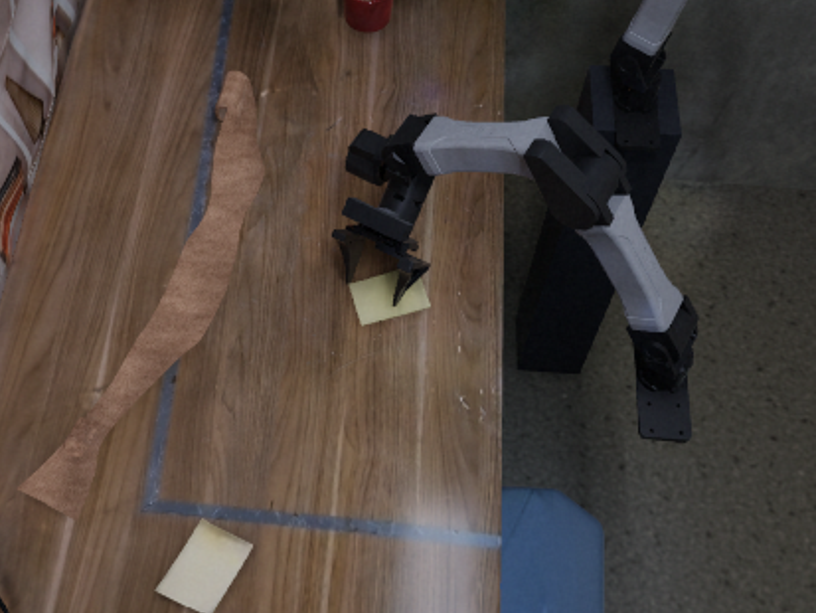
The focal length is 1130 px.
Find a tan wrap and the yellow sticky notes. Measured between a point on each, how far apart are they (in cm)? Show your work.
Tan wrap: at (244, 173), depth ≈ 176.8 cm
Yellow sticky notes: at (214, 574), depth ≈ 142.5 cm
Offset in the image plane ≈ 53.1 cm
Depth offset = 176.8 - 142.5 = 34.3 cm
Distance = sqrt(offset in the image plane^2 + depth offset^2) = sqrt(53.1^2 + 34.3^2) = 63.2 cm
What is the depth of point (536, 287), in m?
2.33
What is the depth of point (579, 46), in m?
2.47
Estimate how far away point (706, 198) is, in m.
2.79
